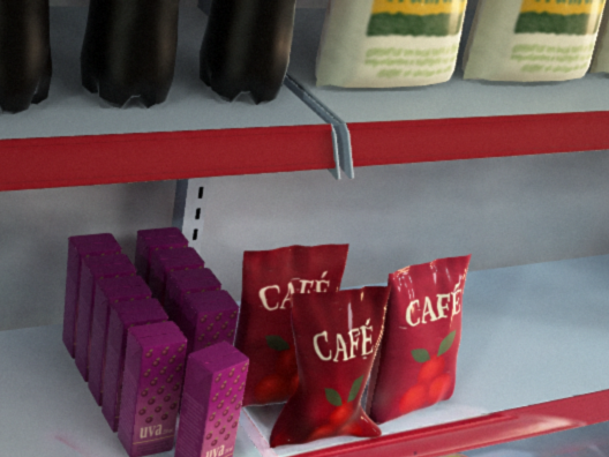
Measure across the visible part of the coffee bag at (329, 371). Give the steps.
Real span ≈ 15.8 cm
Edges: (325, 438), (334, 292)
Span in pixels = √((334 − 325)² + (438 − 292)²) = 146 px
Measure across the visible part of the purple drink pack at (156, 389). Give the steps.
Real span ≈ 5.8 cm
Edges: (122, 386), (179, 392)
Span in pixels = √((179 − 122)² + (392 − 386)²) = 57 px
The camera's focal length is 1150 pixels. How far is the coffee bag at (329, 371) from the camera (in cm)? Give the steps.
Depth = focal length × real span ÷ span in pixels = 1150 × 15.8 ÷ 146 = 124.5 cm
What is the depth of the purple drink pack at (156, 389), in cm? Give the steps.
Depth = focal length × real span ÷ span in pixels = 1150 × 5.8 ÷ 57 = 117.0 cm
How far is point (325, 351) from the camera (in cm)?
117.0
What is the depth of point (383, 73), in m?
1.054
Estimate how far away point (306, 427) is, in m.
1.196
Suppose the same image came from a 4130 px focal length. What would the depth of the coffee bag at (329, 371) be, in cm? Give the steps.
Depth = focal length × real span ÷ span in pixels = 4130 × 15.8 ÷ 146 = 446.9 cm
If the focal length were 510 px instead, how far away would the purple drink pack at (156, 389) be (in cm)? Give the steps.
Depth = focal length × real span ÷ span in pixels = 510 × 5.8 ÷ 57 = 51.9 cm
